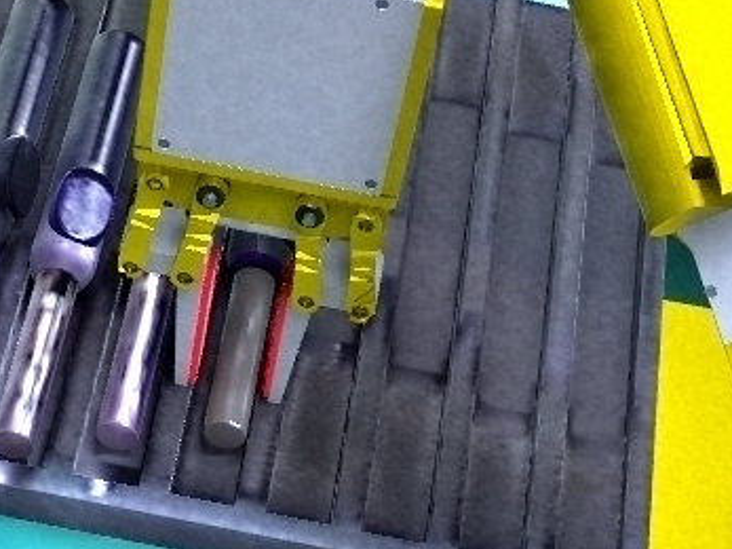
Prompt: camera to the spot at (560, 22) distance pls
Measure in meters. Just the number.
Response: 1.132

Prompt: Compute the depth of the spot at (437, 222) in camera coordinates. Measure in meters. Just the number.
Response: 1.035

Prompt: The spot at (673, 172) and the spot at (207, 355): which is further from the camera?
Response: spot at (207, 355)

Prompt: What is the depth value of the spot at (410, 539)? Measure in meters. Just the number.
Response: 0.923

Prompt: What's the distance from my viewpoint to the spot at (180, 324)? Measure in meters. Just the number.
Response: 0.915

